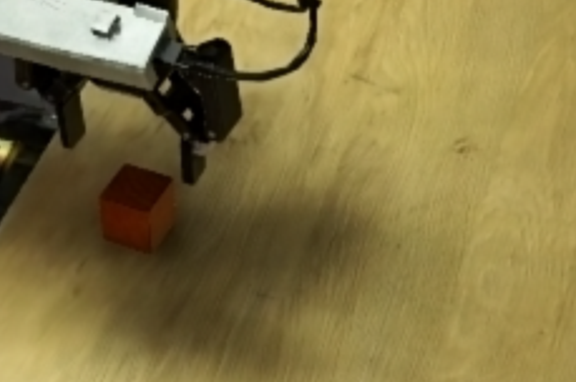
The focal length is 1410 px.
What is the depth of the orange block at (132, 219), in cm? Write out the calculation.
Actual span ≈ 5.4 cm
Edge pixels: (124, 245), (149, 171)
Span in the image = √((149 − 124)² + (245 − 171)²) = 78 px
Depth = focal length × actual span ÷ span in the image = 1410 × 5.4 ÷ 78 = 97.6 cm
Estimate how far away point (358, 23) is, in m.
1.12
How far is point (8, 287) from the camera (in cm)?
96.0
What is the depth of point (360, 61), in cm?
109.3
